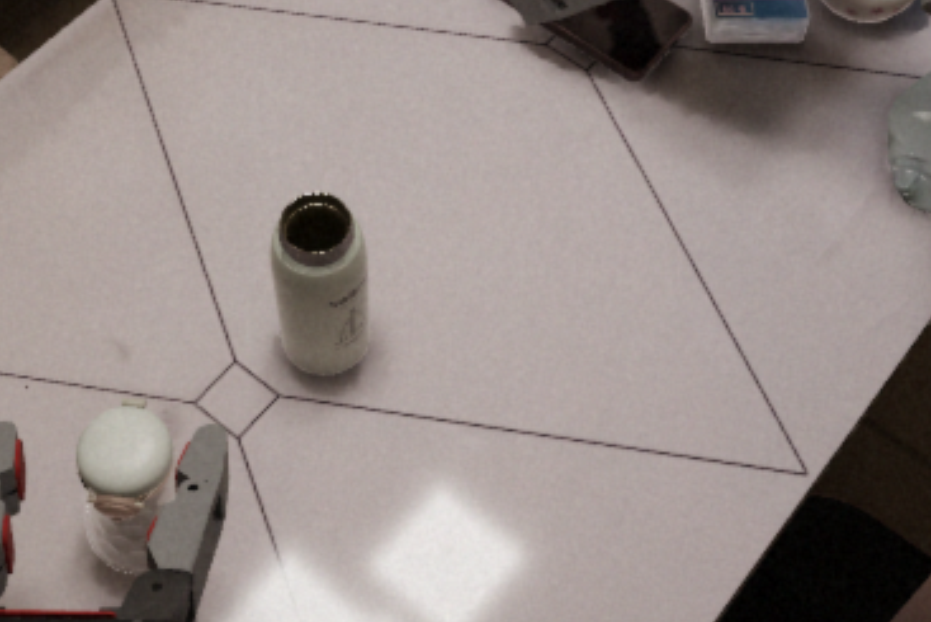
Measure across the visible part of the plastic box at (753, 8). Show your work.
Actual span ≈ 8.8 cm
Edges: (702, 8), (808, 8)
Span in the image = 808 − 702 = 106 px
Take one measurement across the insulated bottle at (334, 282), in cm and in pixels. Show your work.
Actual span ≈ 6.3 cm
Edges: (274, 286), (367, 281)
Span in the image = √((367 − 274)² + (286 − 281)²) = 93 px
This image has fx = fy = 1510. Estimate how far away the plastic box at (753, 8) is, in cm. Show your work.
Depth = focal length × actual span ÷ span in the image = 1510 × 8.8 ÷ 106 = 125.4 cm
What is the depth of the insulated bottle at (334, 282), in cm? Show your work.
Depth = focal length × actual span ÷ span in the image = 1510 × 6.3 ÷ 93 = 102.3 cm
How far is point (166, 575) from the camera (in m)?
0.784
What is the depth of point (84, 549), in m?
1.027
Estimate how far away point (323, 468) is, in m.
1.062
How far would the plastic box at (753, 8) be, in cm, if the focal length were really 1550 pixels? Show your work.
Depth = focal length × actual span ÷ span in the image = 1550 × 8.8 ÷ 106 = 128.7 cm
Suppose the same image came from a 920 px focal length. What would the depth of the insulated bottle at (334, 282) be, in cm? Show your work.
Depth = focal length × actual span ÷ span in the image = 920 × 6.3 ÷ 93 = 62.3 cm
